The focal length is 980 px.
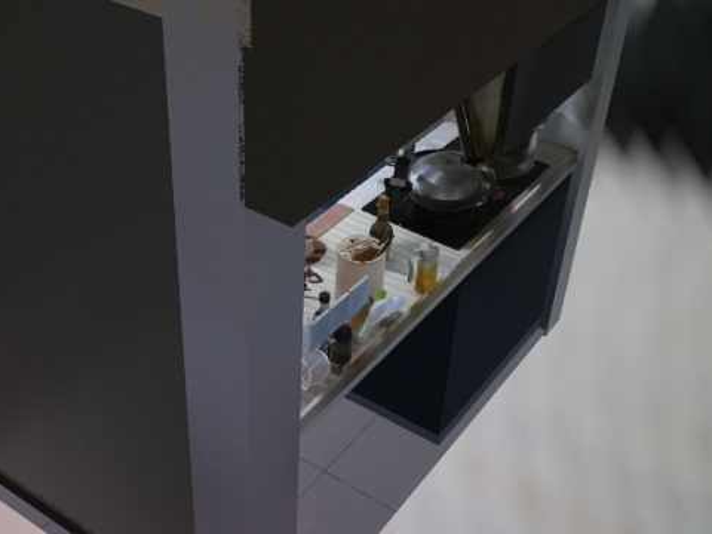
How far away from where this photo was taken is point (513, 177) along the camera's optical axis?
3748mm

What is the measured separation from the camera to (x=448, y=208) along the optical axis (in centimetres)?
339.7

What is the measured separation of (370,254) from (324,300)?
1.313ft

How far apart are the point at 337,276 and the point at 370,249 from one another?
14.2 centimetres

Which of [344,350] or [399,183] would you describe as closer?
[344,350]

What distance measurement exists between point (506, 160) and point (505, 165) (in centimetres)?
2.0

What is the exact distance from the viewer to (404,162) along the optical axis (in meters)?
3.02

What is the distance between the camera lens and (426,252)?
10.086ft

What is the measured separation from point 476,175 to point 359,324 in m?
0.87

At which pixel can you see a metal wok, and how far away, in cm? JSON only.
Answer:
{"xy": [436, 206], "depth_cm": 339.4}

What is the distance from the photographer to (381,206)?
319.2 centimetres

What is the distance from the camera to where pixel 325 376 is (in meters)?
2.74

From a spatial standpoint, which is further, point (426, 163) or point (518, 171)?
point (518, 171)

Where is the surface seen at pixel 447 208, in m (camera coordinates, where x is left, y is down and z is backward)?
(-0.315, -0.203, -3.398)

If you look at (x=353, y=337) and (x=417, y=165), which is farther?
(x=417, y=165)

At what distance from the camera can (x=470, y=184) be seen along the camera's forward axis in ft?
11.20

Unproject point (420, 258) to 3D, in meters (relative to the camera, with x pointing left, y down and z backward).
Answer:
(-0.203, -0.026, -3.092)

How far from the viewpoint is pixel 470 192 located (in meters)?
3.40
